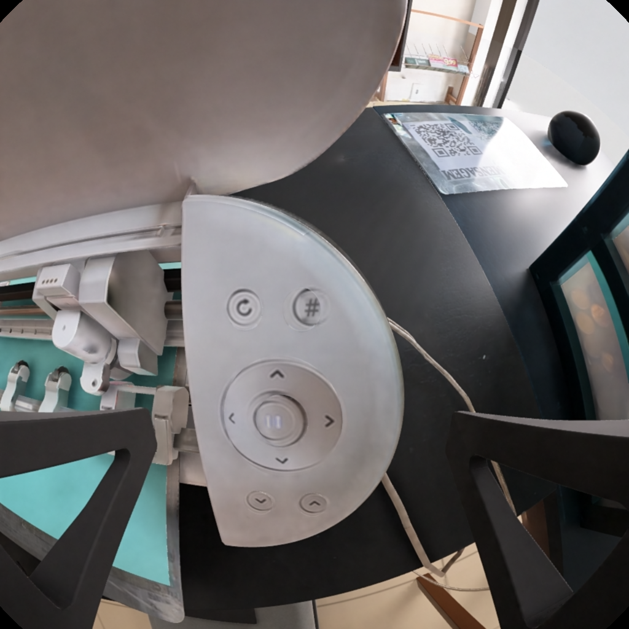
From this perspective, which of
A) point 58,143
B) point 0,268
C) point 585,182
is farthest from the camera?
point 585,182

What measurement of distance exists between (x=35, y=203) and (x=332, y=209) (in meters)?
0.211

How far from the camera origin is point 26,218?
93 millimetres

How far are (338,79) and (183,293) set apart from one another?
80 millimetres

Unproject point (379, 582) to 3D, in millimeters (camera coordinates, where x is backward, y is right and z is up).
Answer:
(-124, 40, -162)

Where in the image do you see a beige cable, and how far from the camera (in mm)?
[441,572], 130 mm

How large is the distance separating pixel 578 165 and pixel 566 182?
0.091 m

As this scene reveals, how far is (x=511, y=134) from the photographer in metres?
0.291

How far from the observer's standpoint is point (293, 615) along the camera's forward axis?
0.447 metres

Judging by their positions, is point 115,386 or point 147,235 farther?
point 115,386

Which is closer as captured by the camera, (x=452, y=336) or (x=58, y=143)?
(x=58, y=143)

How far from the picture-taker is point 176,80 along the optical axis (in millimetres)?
64

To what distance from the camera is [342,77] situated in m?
0.067

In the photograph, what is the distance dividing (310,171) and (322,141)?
0.192 meters

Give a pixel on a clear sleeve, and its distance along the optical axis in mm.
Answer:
(457, 157), 264 mm

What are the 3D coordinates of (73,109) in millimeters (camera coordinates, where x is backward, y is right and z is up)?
(-63, -87, 74)

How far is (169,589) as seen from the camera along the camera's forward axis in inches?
3.61

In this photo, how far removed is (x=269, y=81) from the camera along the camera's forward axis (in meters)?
0.068

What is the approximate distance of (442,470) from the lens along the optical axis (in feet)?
0.503
